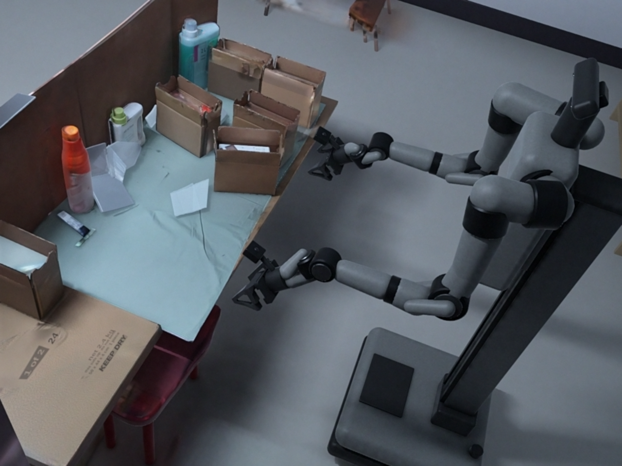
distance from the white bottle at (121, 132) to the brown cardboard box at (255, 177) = 1.5 ft
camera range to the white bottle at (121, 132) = 6.6 ft
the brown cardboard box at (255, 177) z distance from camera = 6.7 ft
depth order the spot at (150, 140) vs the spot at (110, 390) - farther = The spot at (150, 140)
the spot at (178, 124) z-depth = 7.0 ft
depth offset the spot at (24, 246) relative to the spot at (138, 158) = -1.8 ft
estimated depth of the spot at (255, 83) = 7.7 ft
